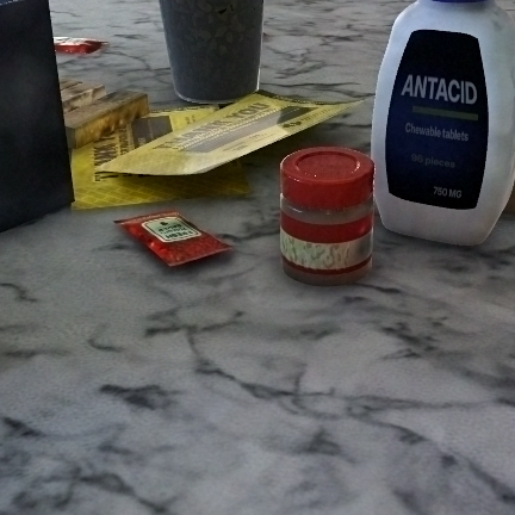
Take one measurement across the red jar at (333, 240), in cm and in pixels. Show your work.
Physical size: about 4.4 cm
Opposite edges: (280, 239), (373, 241)
Apparent size = sqrt((373 - 280)^2 + (241 - 239)^2) = 93 px
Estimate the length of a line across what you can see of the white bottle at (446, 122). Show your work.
Physical size: about 11.7 cm
Opposite edges: (439, 241), (455, 3)
Apparent size = sqrt((455 - 439)^2 + (241 - 3)^2) = 239 px
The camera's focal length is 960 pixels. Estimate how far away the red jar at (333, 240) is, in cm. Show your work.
Depth = focal length * physical size / apparent size = 960 * 4.4 / 93 = 45.4 cm
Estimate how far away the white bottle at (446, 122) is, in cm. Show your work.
Depth = focal length * physical size / apparent size = 960 * 11.7 / 239 = 47.0 cm
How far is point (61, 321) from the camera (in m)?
0.44
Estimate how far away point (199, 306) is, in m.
0.44
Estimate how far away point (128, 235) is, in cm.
51.0
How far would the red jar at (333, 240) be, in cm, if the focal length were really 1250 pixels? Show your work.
Depth = focal length * physical size / apparent size = 1250 * 4.4 / 93 = 59.1 cm
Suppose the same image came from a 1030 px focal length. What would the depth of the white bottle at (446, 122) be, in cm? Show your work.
Depth = focal length * physical size / apparent size = 1030 * 11.7 / 239 = 50.4 cm
